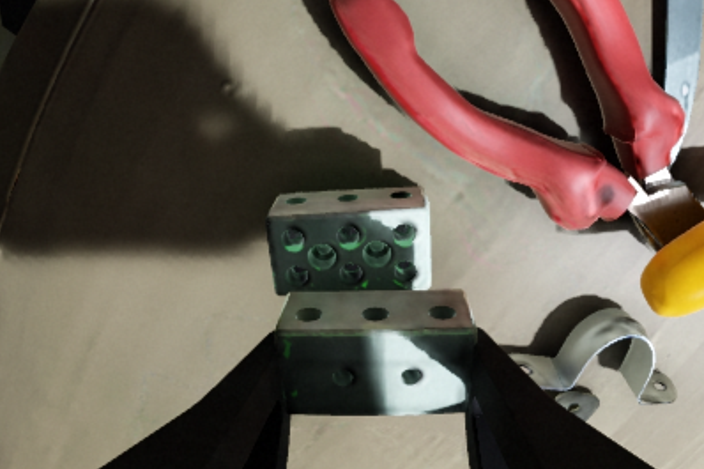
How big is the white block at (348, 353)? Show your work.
Real span ≈ 3.6 cm
Edges: (277, 355), (473, 351)
Span in the image = √((473 − 277)² + (355 − 351)²) = 196 px
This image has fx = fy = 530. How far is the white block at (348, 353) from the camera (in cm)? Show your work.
Distance = focal length × real span ÷ span in the image = 530 × 3.6 ÷ 196 = 9.7 cm
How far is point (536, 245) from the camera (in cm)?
15.6
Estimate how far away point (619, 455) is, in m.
0.055
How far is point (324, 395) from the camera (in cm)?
9.9
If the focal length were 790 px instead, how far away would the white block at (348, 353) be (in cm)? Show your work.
Distance = focal length × real span ÷ span in the image = 790 × 3.6 ÷ 196 = 14.5 cm
